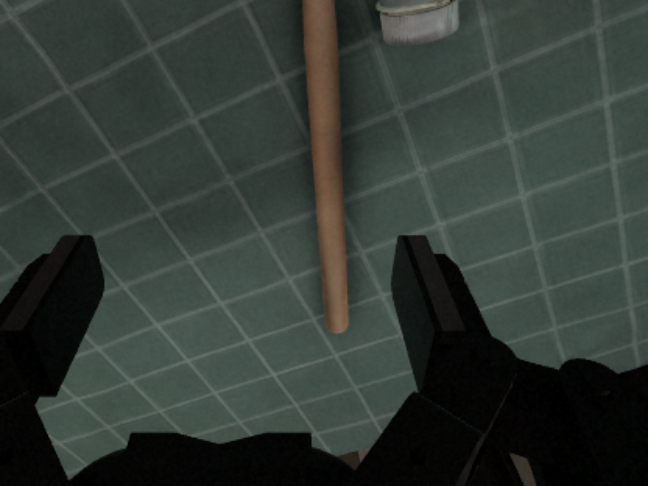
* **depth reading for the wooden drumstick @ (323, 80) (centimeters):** 21.3
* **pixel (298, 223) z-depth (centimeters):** 28.0
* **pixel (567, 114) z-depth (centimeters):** 25.2
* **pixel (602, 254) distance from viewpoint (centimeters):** 31.2
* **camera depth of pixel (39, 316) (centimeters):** 10.2
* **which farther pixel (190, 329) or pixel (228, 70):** pixel (190, 329)
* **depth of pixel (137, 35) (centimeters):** 20.9
